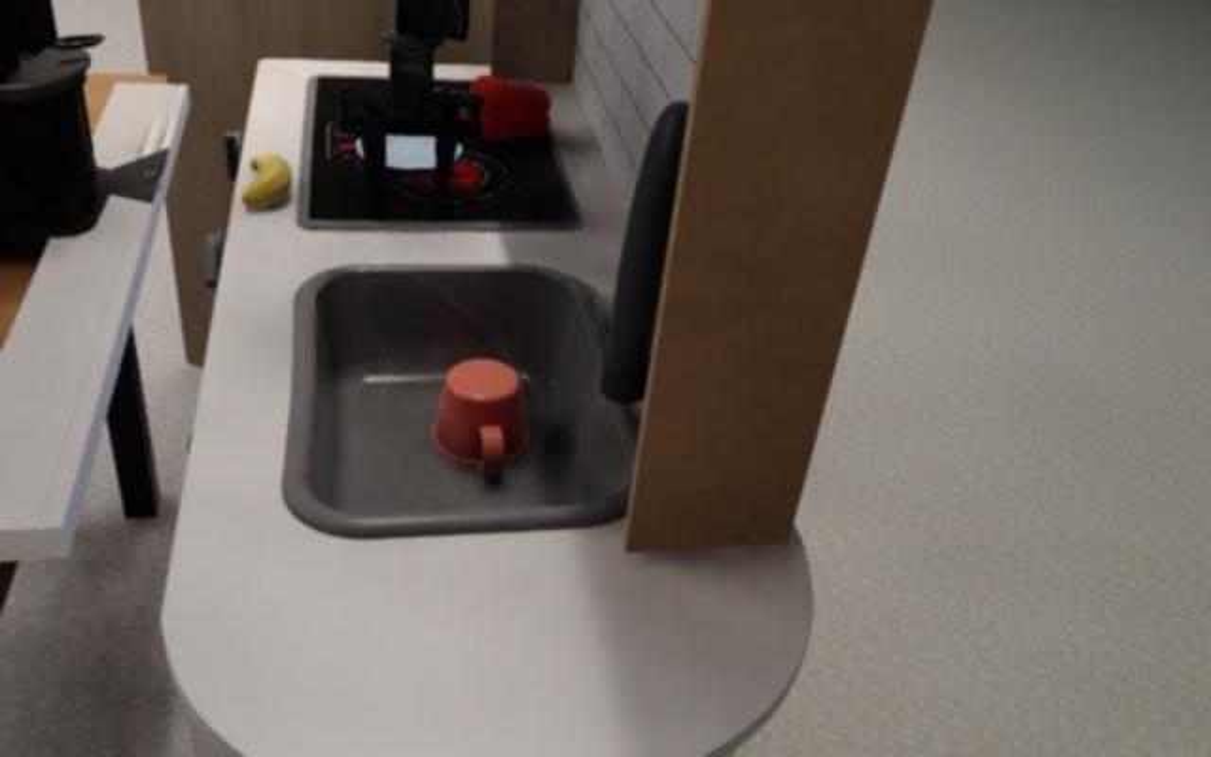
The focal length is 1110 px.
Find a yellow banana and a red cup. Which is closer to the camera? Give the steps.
Yellow banana: at (269, 182), depth ≈ 74.8 cm
Red cup: at (496, 424), depth ≈ 64.4 cm
Depths: 64.4 < 74.8
Closer to the camera: red cup
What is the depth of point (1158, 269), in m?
2.103
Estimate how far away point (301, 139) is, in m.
0.852
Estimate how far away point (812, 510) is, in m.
1.424
